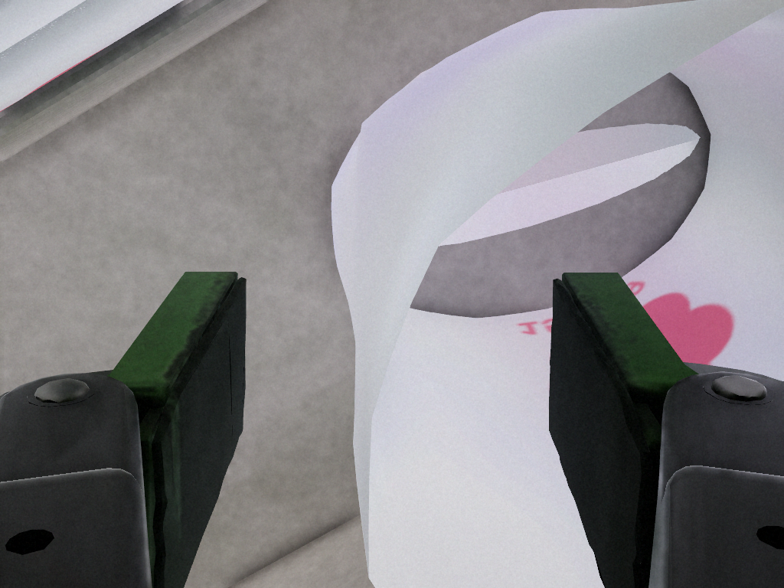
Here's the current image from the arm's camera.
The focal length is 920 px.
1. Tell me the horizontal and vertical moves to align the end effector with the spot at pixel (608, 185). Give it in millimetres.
right by 54, up by 0
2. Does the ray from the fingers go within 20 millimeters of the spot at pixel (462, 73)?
no
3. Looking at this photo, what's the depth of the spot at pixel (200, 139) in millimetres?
225
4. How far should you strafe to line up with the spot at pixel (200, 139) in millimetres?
left by 48
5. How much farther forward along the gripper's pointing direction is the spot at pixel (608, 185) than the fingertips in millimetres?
116
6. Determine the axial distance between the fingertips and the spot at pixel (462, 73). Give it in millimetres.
27
